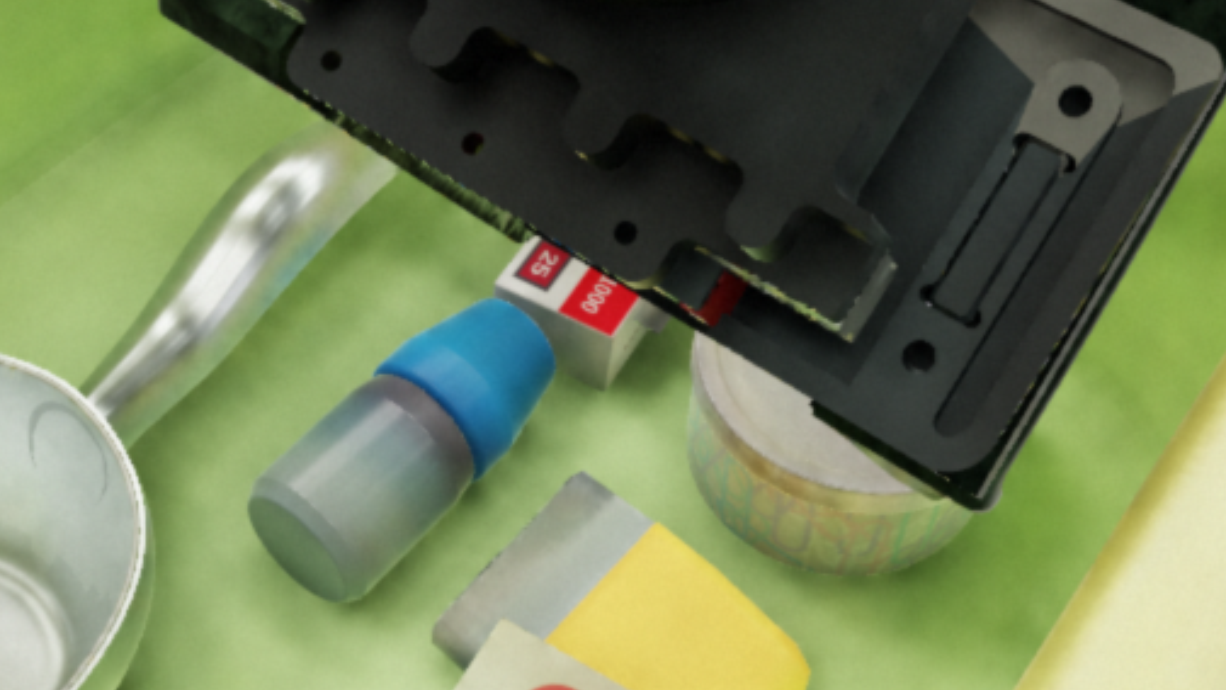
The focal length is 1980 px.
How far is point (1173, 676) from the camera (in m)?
0.20
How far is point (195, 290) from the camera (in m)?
0.35
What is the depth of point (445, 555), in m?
0.36
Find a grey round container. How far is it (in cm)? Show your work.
Pixel: (829, 533)
Endpoints: (687, 453), (925, 558)
Apparent span = √((925 - 687)² + (558 - 453)²) = 260 px
True span ≈ 4.8 cm
Depth = focal length × true span / apparent span = 1980 × 4.8 / 260 = 36.6 cm
